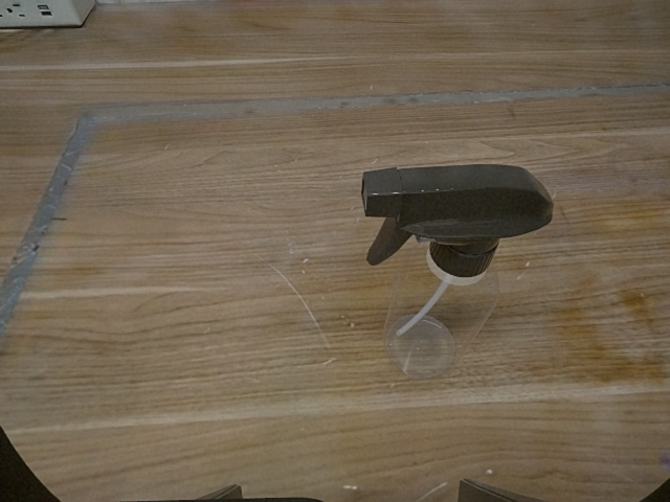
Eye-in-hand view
Give me the range from the camera to the point at x=461, y=187.
A. 17.6 centimetres
B. 9.1 centimetres
C. 33.8 centimetres
=> A.
How far from the camera would you say the point at x=544, y=27 is?
A. 21.7 centimetres
B. 12.8 centimetres
C. 61.7 centimetres
D. 36.6 centimetres
=> C.
Find the distance between the clear spray bottle near x=460, y=310 and the camera.
A. 22.8 centimetres
B. 13.3 centimetres
C. 7.8 centimetres
D. 38.9 centimetres
=> A.
Checking: how far is the black sprayer near x=460, y=217 from my camera right now?
A. 5.3 centimetres
B. 10.0 centimetres
C. 18.8 centimetres
D. 2.8 centimetres
=> C.
